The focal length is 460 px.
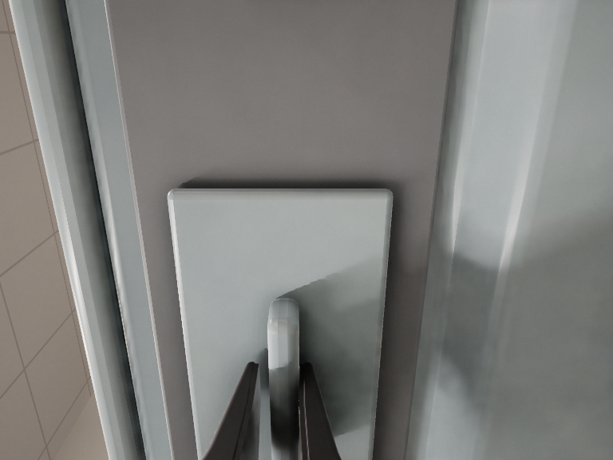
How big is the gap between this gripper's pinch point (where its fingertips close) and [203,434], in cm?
2.9

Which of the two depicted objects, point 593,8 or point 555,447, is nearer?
point 593,8

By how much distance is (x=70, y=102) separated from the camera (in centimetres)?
9.7

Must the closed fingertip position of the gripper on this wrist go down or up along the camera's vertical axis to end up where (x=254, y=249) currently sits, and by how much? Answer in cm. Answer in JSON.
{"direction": "up", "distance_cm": 3.3}

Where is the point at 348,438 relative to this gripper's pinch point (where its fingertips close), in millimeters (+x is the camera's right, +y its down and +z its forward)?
(18, 19, 10)

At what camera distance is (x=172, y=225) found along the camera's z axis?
0.331 feet

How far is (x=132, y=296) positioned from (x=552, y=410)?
4.16 inches

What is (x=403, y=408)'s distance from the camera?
127 mm

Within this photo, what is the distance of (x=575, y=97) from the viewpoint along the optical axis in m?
0.081

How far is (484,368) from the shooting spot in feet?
0.347

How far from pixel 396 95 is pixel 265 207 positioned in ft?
0.118

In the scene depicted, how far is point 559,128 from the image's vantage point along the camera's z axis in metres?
0.083

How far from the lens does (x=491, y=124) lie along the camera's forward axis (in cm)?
9.3

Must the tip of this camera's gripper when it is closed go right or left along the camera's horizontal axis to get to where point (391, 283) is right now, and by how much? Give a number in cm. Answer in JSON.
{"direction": "right", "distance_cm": 2.7}

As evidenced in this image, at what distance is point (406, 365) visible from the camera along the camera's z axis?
0.399ft

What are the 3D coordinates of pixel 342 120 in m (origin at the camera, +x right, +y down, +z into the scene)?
(0.008, -0.023, 0.097)

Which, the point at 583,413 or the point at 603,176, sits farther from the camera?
the point at 583,413

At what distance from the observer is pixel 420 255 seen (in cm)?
10.9

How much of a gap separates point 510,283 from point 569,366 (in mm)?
27

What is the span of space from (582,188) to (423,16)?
0.148 feet

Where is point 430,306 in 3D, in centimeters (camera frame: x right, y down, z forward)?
(3.2, 2.0, 11.8)

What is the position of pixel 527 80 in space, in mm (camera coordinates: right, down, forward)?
(40, -27, 83)

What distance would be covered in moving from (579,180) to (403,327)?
53 millimetres

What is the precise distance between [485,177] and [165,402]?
0.329 ft
